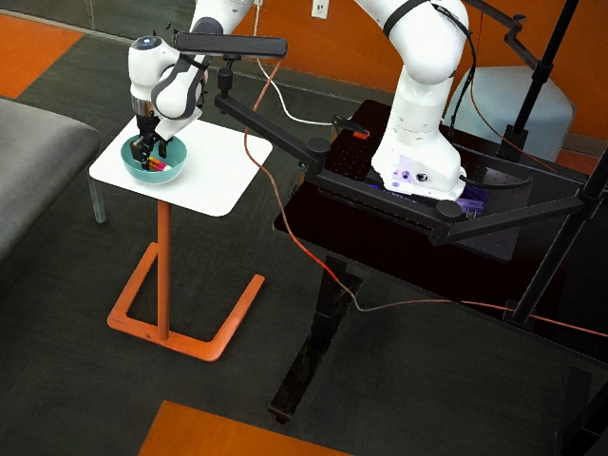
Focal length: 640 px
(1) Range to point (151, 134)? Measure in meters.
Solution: About 1.60 metres from the camera.
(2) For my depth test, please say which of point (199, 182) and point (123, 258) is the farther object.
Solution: Point (123, 258) sits farther back.
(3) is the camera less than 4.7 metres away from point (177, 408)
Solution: Yes.
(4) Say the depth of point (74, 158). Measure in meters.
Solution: It's roughly 2.04 metres from the lens.
